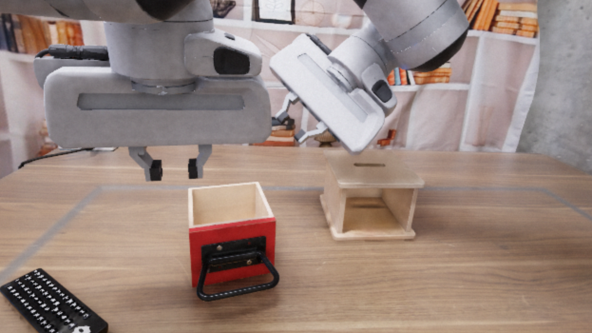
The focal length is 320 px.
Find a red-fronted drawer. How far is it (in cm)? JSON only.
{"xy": [225, 235], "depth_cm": 42.5}
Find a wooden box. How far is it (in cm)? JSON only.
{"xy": [368, 203], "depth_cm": 66.2}
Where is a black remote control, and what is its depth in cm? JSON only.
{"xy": [37, 309], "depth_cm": 36.5}
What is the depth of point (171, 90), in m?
0.279
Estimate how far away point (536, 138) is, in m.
1.103
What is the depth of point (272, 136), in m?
0.963
